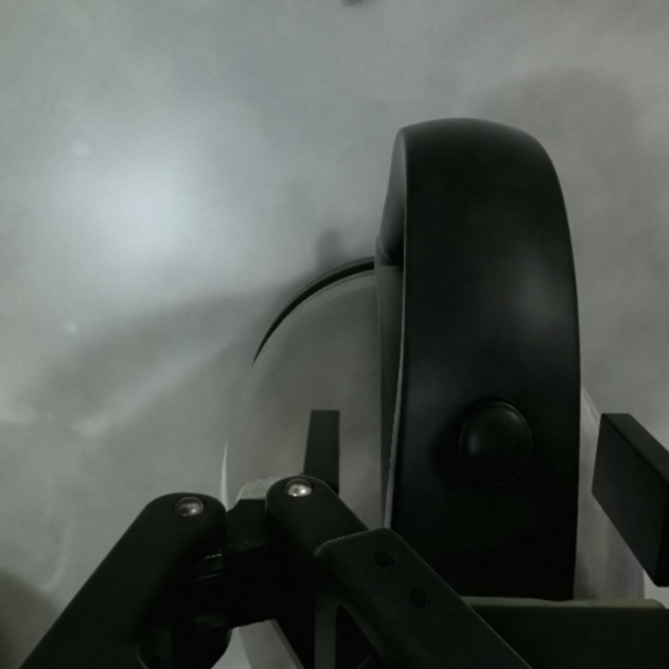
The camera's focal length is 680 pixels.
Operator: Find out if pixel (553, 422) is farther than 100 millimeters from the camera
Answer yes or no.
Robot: yes
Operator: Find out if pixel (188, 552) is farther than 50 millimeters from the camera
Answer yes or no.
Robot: yes
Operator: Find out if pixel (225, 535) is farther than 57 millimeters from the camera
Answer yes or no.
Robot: yes
